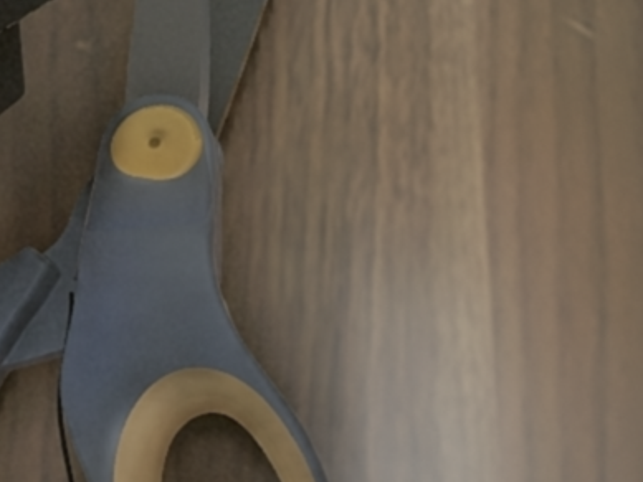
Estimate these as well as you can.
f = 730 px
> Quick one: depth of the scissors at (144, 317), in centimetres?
approximately 11.2 centimetres
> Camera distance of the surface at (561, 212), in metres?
approximately 0.137 metres
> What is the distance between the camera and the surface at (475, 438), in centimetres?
approximately 12.3 centimetres
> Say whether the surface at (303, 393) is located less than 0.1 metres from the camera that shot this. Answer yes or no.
no
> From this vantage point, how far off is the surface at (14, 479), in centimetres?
approximately 12.0 centimetres
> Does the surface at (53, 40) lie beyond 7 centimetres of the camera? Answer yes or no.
yes
